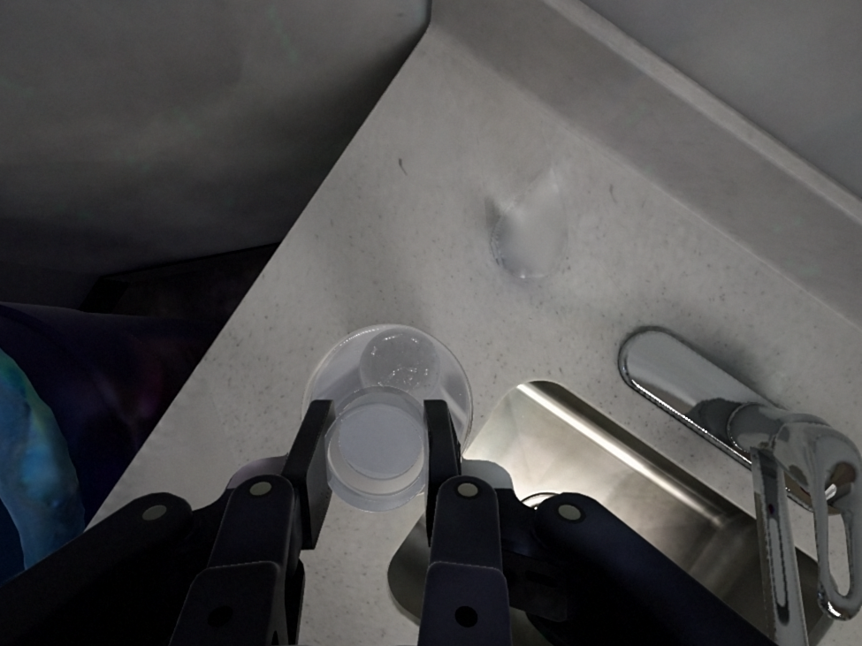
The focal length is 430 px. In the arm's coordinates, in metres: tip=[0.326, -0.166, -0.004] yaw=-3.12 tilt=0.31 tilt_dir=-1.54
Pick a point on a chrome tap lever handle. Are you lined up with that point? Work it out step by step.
Chrome tap lever handle: at (838, 469)
Going straight down, the gripper lands at: (390, 394)
Offset right in the picture ≈ 0.308 m
Offset up in the picture ≈ -0.069 m
Picture right, in the arm's axes = (cos(yaw), sin(yaw)) = (cos(-3.12), sin(-3.12)) = (-1.000, -0.022)
Picture up, in the arm's axes = (-sin(yaw), cos(yaw)) = (0.022, -1.000)
Move = offset right × picture right + offset up × picture up = 0.308 × (-1.000, -0.022) + (-0.069) × (0.022, -1.000) = (-0.310, 0.062) m
Target = tip + move = (0.326, -0.166) + (-0.310, 0.062) = (0.016, -0.104) m
Distance to move = √((-0.310)² + 0.062²) = 0.316 m
Lined up (within 0.02 m)? 0.316 ≥ 0.02, so no
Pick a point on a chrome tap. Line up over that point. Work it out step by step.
Chrome tap: at (795, 642)
Going straight down, the gripper lands at: (390, 394)
Offset right in the picture ≈ 0.259 m
Offset up in the picture ≈ -0.174 m
Picture right, in the arm's axes = (cos(yaw), sin(yaw)) = (cos(-3.12), sin(-3.12)) = (-1.000, -0.022)
Picture up, in the arm's axes = (-sin(yaw), cos(yaw)) = (0.022, -1.000)
Move = offset right × picture right + offset up × picture up = 0.259 × (-1.000, -0.022) + (-0.174) × (0.022, -1.000) = (-0.263, 0.168) m
Target = tip + move = (0.326, -0.166) + (-0.263, 0.168) = (0.063, 0.002) m
Distance to move = √((-0.263)² + 0.168²) = 0.312 m
Lined up already (within 0.02 m)? 0.312 ≥ 0.02, so no
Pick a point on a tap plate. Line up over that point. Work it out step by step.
Tap plate: at (713, 395)
Going straight down, the gripper lands at: (390, 394)
Offset right in the picture ≈ 0.279 m
Offset up in the picture ≈ -0.031 m
Picture right, in the arm's axes = (cos(yaw), sin(yaw)) = (cos(-3.12), sin(-3.12)) = (-1.000, -0.022)
Picture up, in the arm's axes = (-sin(yaw), cos(yaw)) = (0.022, -1.000)
Move = offset right × picture right + offset up × picture up = 0.279 × (-1.000, -0.022) + (-0.031) × (0.022, -1.000) = (-0.280, 0.025) m
Target = tip + move = (0.326, -0.166) + (-0.280, 0.025) = (0.046, -0.141) m
Distance to move = √((-0.280)² + 0.025²) = 0.281 m
Lined up already (within 0.02 m)? 0.281 ≥ 0.02, so no
